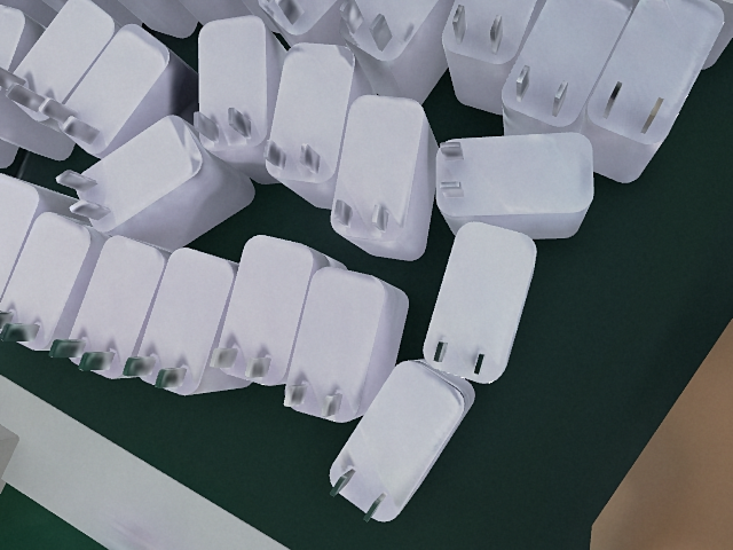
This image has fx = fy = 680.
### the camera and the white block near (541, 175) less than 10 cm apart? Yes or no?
No.

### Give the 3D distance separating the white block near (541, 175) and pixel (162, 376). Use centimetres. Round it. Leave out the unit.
14

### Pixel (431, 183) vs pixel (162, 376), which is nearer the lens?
pixel (162, 376)

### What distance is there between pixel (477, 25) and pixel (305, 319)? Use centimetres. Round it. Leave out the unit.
12

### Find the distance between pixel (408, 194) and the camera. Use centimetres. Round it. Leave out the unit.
23

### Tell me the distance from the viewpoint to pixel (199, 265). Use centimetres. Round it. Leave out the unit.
25

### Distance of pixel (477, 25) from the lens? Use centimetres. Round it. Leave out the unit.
23

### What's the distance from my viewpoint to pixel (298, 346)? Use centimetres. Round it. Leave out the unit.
23

